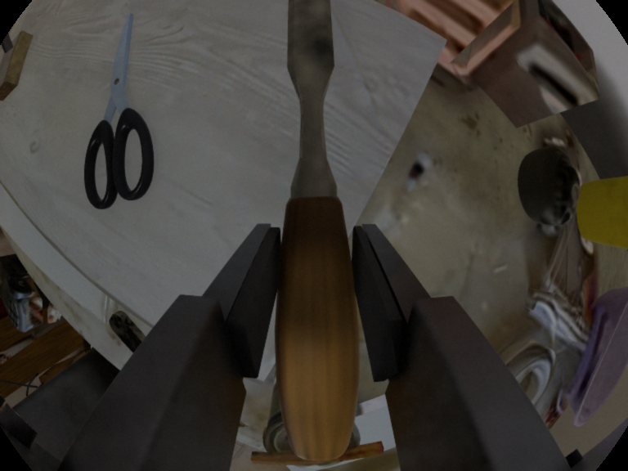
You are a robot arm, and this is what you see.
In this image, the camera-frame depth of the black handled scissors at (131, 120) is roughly 137 mm.
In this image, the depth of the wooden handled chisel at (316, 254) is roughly 64 mm.
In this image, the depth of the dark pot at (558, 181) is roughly 170 mm.
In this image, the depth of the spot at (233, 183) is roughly 156 mm.
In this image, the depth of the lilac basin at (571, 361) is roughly 228 mm.
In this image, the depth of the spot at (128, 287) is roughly 168 mm.
